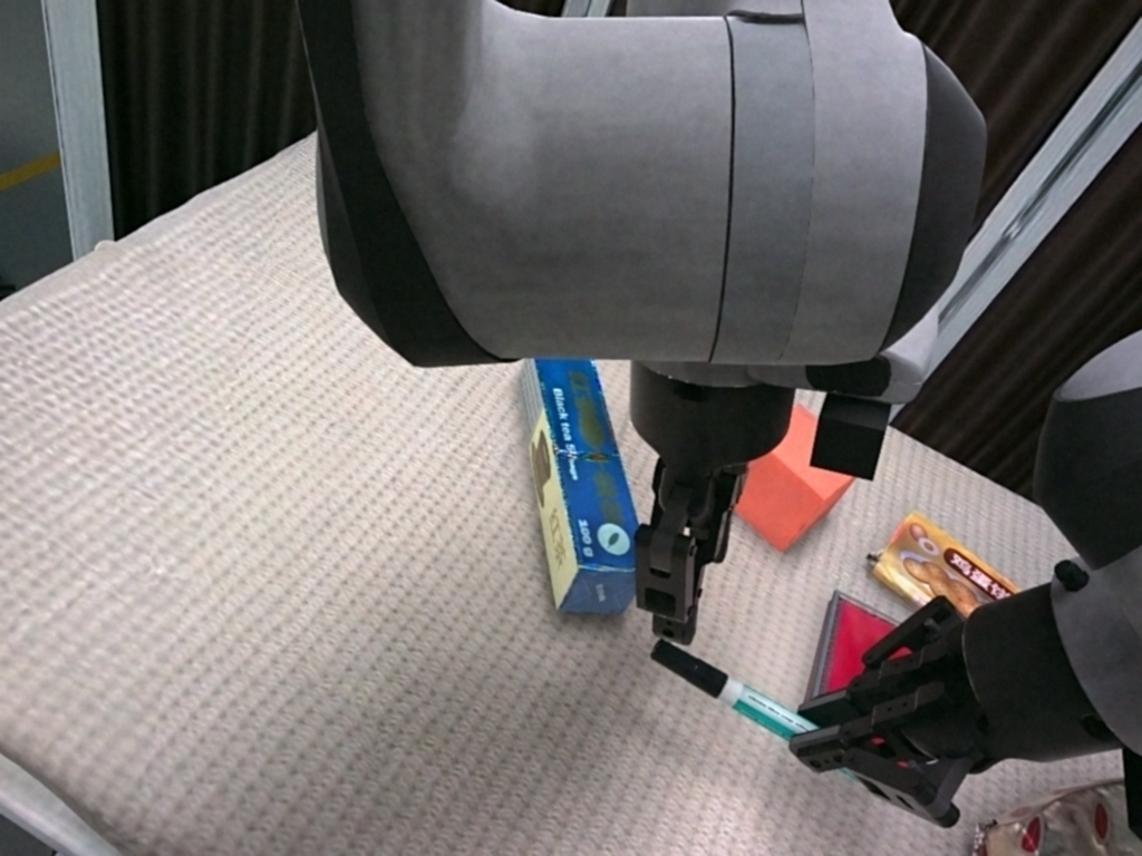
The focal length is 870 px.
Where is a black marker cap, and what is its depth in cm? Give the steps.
Position in the image: (679, 667)
Edges: (654, 646), (723, 688)
Size in pixels = √((723 - 654)² + (688 - 646)²) = 81 px
Actual size ≈ 4.5 cm
Depth = focal length × actual size / size in pixels = 870 × 4.5 / 81 = 48.3 cm
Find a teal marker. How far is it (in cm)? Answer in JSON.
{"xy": [782, 727], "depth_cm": 49.7}
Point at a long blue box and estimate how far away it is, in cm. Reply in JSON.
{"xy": [578, 489], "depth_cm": 57.5}
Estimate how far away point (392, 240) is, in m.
0.21
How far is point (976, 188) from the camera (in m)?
0.22
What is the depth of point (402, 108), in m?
0.18
